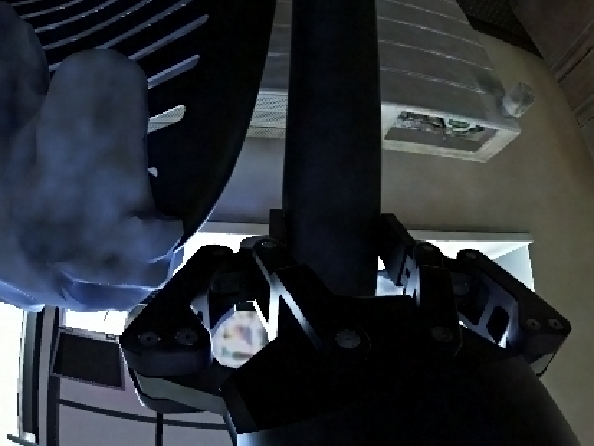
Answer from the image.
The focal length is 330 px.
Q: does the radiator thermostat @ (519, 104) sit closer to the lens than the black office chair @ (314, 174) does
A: no
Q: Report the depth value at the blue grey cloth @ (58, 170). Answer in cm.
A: 13.3 centimetres
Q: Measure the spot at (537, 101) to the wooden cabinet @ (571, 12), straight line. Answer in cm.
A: 29.3 centimetres
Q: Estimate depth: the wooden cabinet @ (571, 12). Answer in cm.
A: 51.4 centimetres
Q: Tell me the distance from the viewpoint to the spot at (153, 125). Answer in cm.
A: 47.3 centimetres
